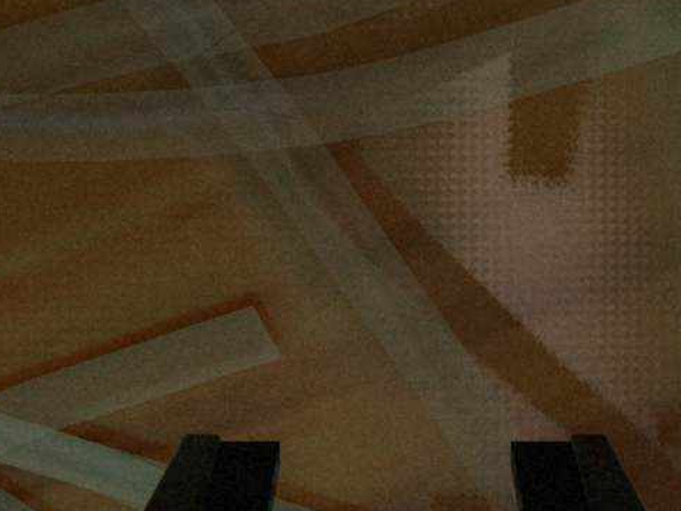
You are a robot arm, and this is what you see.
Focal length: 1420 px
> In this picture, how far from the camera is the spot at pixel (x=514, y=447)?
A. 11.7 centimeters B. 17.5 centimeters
B
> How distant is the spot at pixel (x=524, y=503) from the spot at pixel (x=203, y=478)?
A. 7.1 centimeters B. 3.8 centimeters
B
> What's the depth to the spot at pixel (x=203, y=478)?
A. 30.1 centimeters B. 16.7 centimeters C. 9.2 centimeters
B
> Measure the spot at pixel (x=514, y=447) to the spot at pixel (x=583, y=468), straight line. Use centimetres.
1.0 centimeters
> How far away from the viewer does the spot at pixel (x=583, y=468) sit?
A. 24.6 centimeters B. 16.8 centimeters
B
